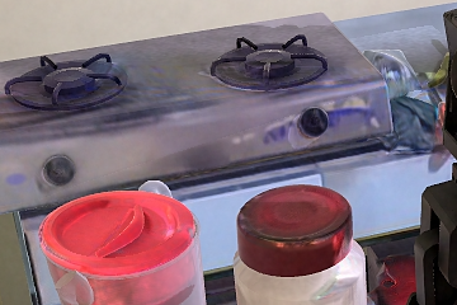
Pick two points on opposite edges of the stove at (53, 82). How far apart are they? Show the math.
Real span ≈ 20.5 cm
Opposite edges: (5, 85), (126, 80)
Span in the image = √((126 - 5)² + (85 - 80)²) = 121 px
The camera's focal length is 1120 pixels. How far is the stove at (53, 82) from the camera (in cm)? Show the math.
Distance from the camera = focal length × real span / span in the image = 1120 × 20.5 / 121 = 189.8 cm
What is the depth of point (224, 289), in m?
2.18
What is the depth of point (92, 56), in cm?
204.0
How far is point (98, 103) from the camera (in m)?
1.84
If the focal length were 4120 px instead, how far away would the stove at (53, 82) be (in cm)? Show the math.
Distance from the camera = focal length × real span / span in the image = 4120 × 20.5 / 121 = 698.0 cm
